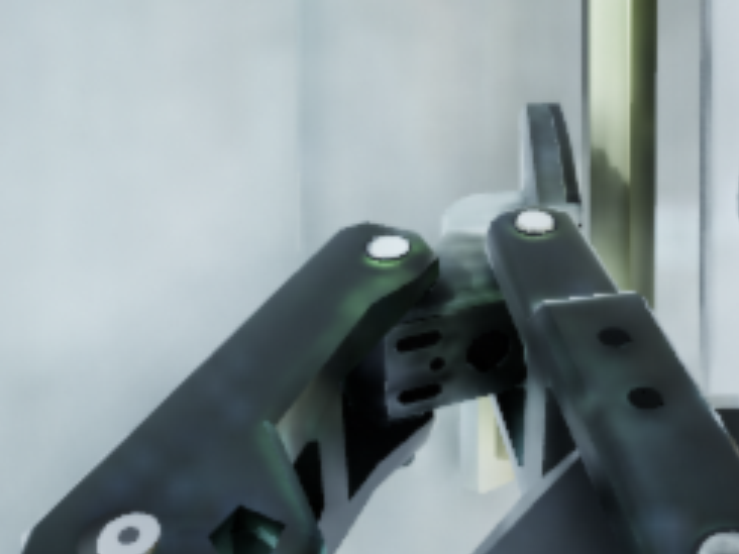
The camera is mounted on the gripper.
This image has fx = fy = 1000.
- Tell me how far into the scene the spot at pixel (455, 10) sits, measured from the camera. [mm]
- Roughly 172 mm.
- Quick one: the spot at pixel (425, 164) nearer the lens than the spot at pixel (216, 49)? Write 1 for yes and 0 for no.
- 0
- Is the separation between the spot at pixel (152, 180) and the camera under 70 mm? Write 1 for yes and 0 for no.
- 0
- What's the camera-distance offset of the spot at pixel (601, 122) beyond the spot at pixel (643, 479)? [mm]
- Roughly 78 mm.
